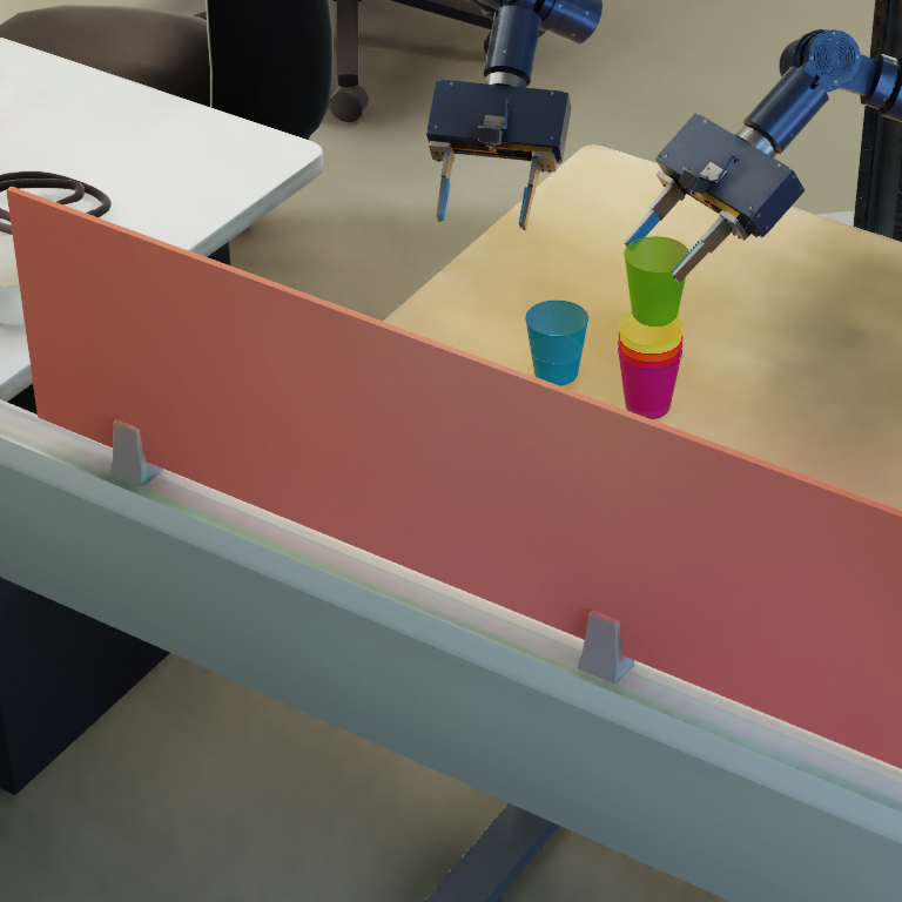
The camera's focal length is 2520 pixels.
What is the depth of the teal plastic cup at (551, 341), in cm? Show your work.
True size ≈ 6.6 cm
Opposite edges: (528, 337), (583, 347)
Size in the image = √((583 - 528)² + (347 - 337)²) = 56 px
Distance from the camera = focal length · true size / size in the image = 2520 · 6.6 / 56 = 297.0 cm
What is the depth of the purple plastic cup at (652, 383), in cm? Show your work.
True size ≈ 6.1 cm
Opposite edges: (622, 383), (675, 384)
Size in the image = √((675 - 622)² + (384 - 383)²) = 53 px
Distance from the camera = focal length · true size / size in the image = 2520 · 6.1 / 53 = 290.0 cm
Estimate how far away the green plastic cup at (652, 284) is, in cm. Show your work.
True size ≈ 10.2 cm
Opposite edges: (647, 325), (658, 236)
Size in the image = √((658 - 647)² + (325 - 236)²) = 90 px
Distance from the camera = focal length · true size / size in the image = 2520 · 10.2 / 90 = 285.6 cm
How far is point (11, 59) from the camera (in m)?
3.604
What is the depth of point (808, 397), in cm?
299.1
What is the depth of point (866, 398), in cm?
299.1
